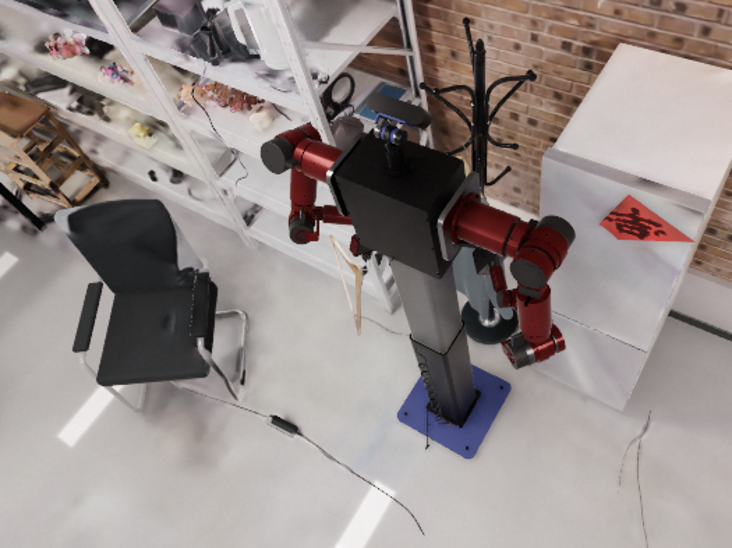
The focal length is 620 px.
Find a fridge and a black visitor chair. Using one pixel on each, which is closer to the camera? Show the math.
Fridge: at (610, 283), depth ≈ 206.5 cm
Black visitor chair: at (145, 340), depth ≈ 291.1 cm
Depths: 206.5 < 291.1
Answer: fridge
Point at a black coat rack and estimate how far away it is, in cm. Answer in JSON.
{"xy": [480, 117], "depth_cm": 194.8}
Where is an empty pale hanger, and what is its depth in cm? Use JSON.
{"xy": [333, 240], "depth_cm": 259.5}
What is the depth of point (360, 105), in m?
2.681
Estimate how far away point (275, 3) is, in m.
1.759
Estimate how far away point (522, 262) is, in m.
1.464
